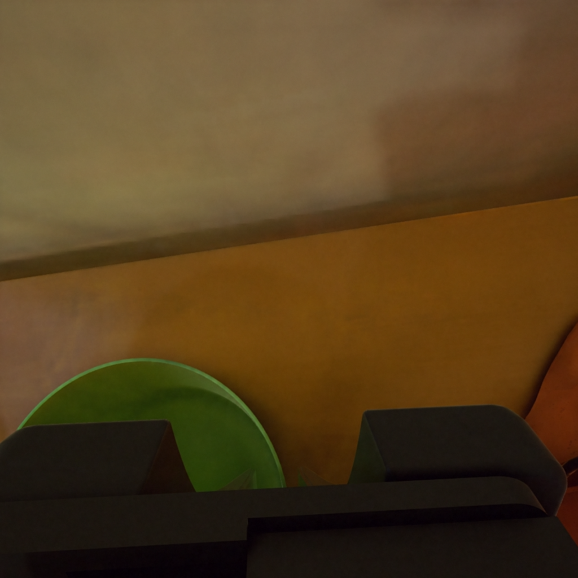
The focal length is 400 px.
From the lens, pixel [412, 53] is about 15 cm away.
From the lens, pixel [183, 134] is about 17 cm away.
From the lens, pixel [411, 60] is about 15 cm away.
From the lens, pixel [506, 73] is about 16 cm away.
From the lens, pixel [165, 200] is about 22 cm away.
